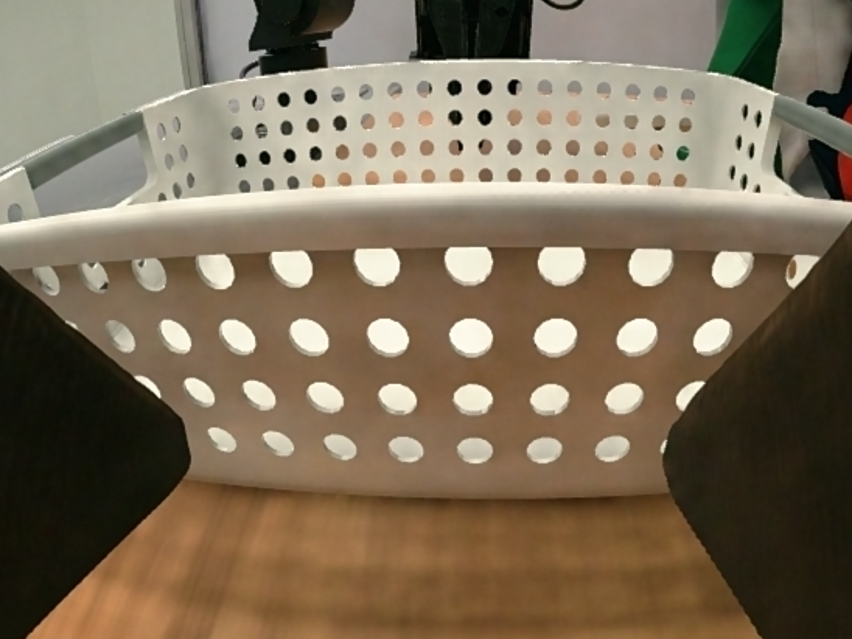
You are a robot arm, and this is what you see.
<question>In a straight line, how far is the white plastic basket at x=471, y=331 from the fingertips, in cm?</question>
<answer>9.7</answer>
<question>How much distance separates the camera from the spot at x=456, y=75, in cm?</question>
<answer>24.8</answer>
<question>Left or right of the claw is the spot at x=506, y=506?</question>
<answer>right</answer>
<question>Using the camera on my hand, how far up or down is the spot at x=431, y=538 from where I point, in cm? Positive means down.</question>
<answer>+4.1</answer>
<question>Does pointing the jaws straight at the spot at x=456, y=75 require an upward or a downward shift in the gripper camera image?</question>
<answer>up</answer>
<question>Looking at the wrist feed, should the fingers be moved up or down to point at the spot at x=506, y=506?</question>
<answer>down</answer>
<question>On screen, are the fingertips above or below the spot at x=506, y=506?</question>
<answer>above</answer>
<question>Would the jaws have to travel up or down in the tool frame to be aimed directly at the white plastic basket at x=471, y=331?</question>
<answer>down</answer>
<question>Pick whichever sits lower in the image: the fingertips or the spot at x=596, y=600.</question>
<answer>the spot at x=596, y=600</answer>
